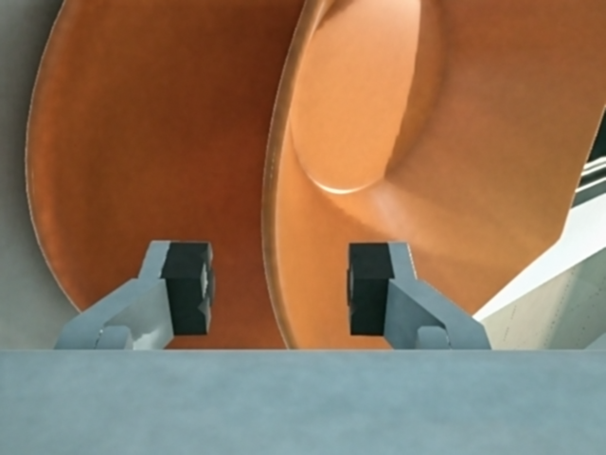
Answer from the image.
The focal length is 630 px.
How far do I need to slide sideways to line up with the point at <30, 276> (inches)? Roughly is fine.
Roughly 3 in left for the point at <30, 276>.
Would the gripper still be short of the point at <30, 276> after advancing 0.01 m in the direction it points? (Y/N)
Y
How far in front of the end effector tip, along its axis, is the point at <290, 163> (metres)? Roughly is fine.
Roughly 0.06 m ahead of the tips.
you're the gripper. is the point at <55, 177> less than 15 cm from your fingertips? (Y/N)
Y
